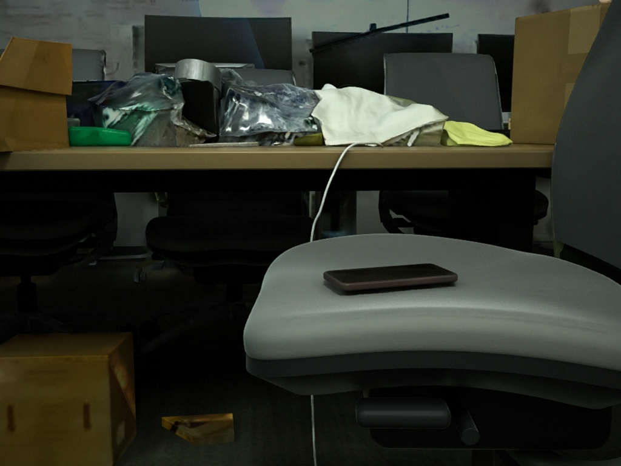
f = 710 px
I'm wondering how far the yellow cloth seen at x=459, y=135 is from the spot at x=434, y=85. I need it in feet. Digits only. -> 4.4
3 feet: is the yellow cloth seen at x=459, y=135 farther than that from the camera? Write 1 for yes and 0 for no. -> 1
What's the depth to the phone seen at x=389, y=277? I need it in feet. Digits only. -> 2.7
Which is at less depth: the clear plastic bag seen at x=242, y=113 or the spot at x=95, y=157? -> spot at x=95, y=157
